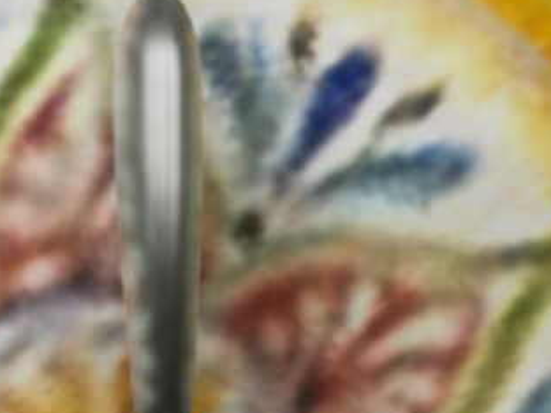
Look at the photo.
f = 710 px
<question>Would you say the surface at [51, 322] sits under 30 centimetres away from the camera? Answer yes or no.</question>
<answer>yes</answer>
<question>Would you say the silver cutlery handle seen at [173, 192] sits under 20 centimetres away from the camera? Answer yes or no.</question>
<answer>yes</answer>
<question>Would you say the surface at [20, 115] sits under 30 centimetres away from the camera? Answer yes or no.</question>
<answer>yes</answer>
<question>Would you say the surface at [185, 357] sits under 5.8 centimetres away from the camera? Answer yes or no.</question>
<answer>no</answer>
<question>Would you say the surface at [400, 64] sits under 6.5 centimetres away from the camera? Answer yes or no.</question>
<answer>no</answer>
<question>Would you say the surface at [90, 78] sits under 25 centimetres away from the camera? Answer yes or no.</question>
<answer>yes</answer>
